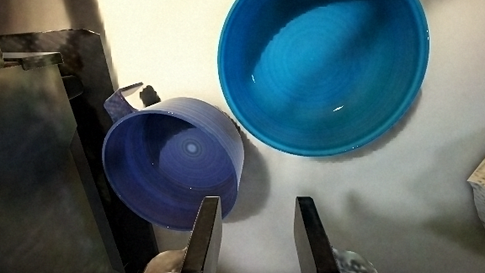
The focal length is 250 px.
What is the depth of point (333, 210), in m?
0.233
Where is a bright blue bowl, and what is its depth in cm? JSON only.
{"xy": [340, 46], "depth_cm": 17.1}
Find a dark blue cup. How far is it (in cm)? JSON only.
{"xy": [186, 146], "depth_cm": 22.8}
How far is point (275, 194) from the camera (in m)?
0.237
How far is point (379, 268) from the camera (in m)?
0.251
